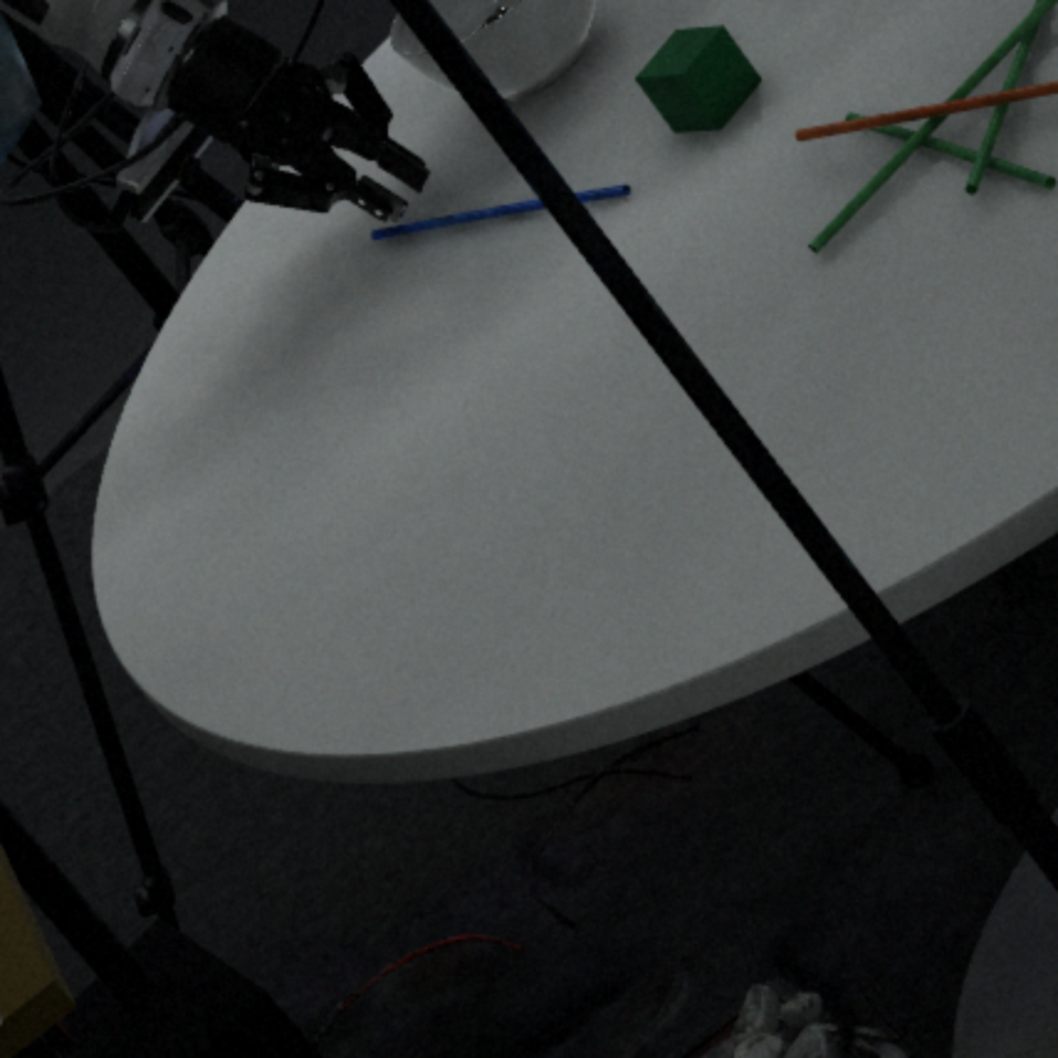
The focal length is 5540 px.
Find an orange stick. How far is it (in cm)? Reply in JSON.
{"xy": [799, 134], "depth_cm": 347.1}
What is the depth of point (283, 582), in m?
3.501
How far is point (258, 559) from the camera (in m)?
3.547
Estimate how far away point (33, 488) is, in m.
4.310
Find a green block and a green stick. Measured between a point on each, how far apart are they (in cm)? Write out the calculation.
Green block: pixel (698, 85), depth ≈ 359.8 cm
Green stick: pixel (863, 194), depth ≈ 339.0 cm
Offset in the image plane ≈ 11.6 cm
Depth offset = 359.8 - 339.0 = 20.8 cm
Straight-line distance = √(offset in the image plane² + depth offset²) = √(11.6² + 20.8²) = 23.8 cm
